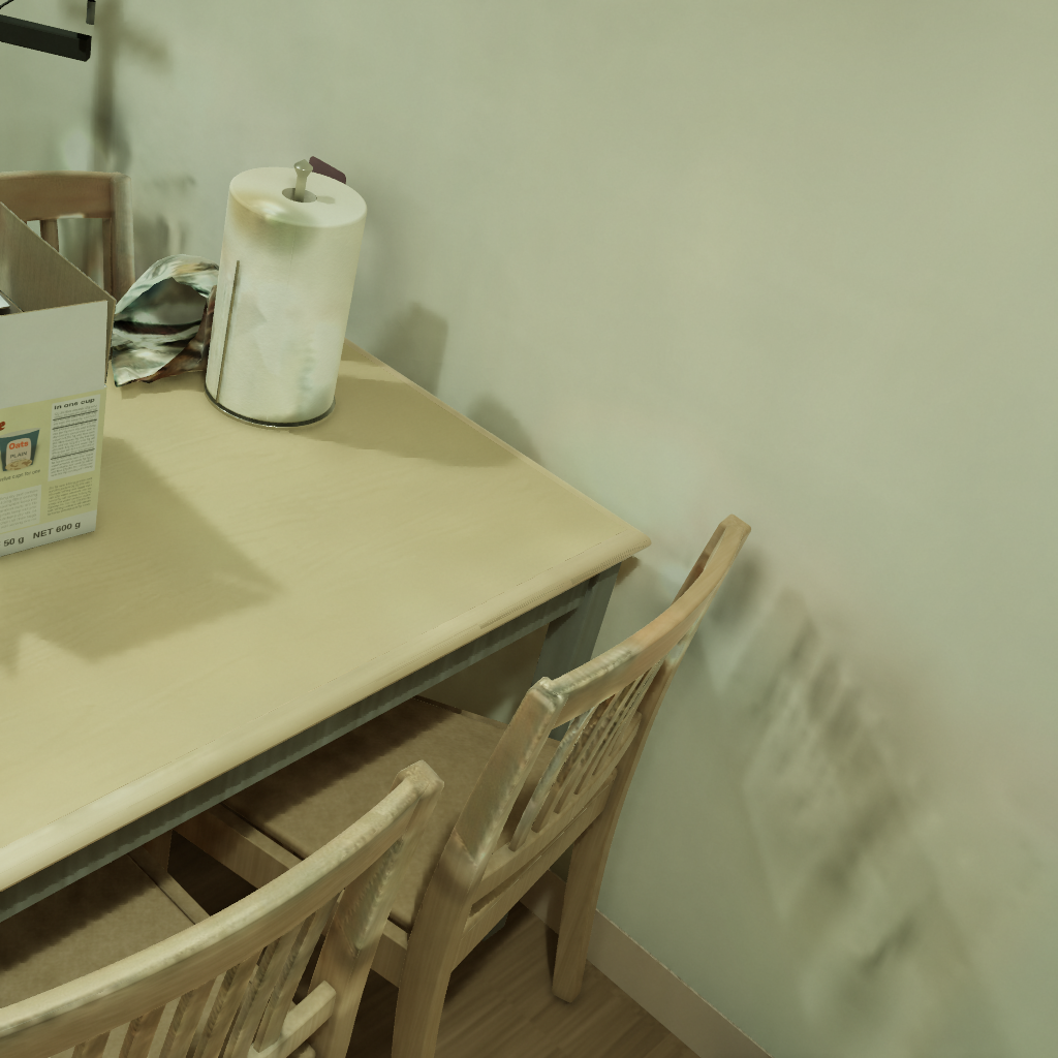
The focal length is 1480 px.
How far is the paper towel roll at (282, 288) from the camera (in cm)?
189.5
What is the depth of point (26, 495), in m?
1.54
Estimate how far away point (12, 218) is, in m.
1.58
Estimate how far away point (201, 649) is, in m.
1.51
